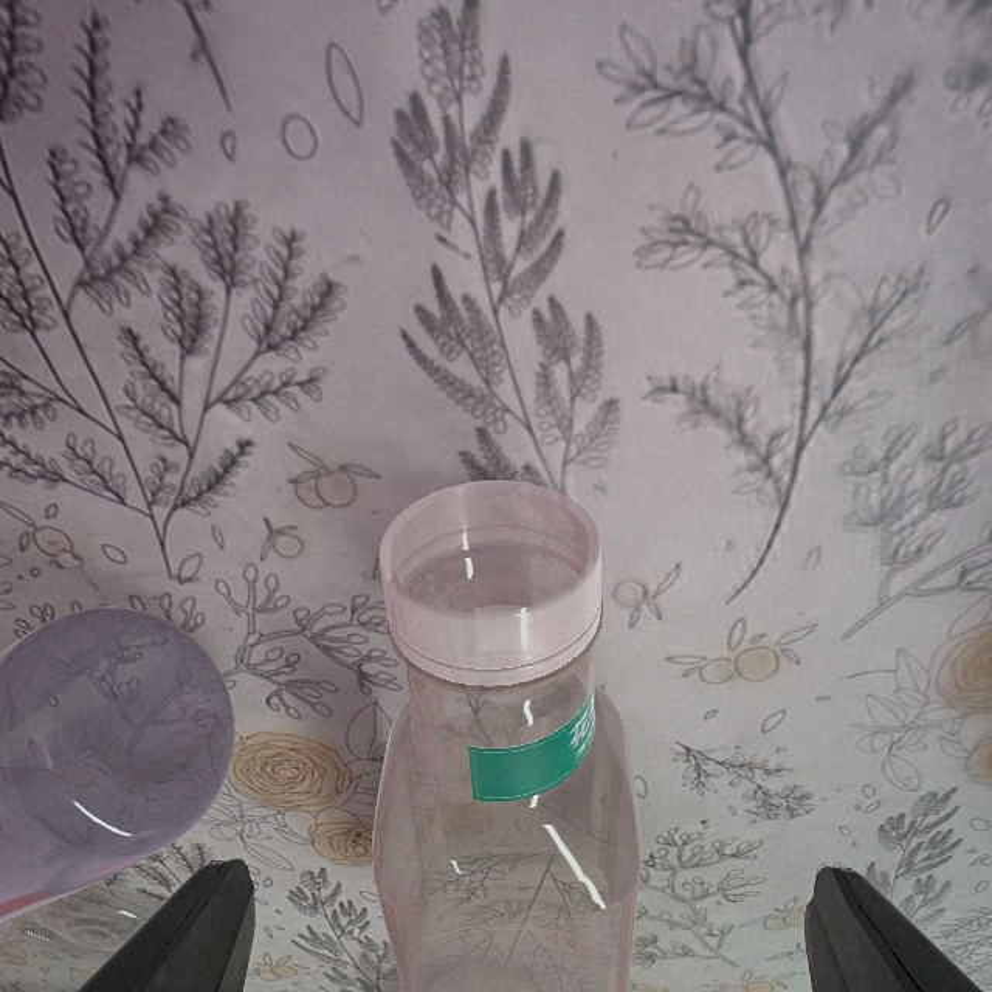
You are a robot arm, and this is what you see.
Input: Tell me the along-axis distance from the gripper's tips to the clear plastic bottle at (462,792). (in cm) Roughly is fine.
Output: 4 centimeters
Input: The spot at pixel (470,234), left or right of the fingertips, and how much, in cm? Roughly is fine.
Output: left by 1 centimeter
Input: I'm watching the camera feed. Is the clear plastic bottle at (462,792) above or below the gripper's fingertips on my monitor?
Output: above
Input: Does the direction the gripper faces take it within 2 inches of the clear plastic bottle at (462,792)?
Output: yes
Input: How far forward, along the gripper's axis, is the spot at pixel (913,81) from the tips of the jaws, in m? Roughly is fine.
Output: 0.07 meters
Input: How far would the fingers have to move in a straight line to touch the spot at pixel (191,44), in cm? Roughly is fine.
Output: 13 centimeters
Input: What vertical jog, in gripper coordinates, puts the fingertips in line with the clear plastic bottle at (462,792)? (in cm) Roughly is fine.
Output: down by 3 centimeters
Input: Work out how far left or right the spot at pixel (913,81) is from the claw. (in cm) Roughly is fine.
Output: right by 6 centimeters
